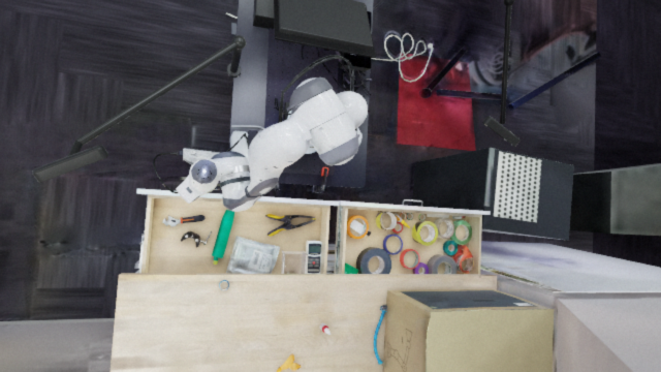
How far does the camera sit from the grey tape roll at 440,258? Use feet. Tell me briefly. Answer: It's 5.9 feet away.
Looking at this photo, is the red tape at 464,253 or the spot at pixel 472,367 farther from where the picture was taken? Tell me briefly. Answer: The farther one is the red tape at 464,253.
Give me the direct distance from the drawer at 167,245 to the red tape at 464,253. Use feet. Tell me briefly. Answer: About 4.3 feet, straight-line.
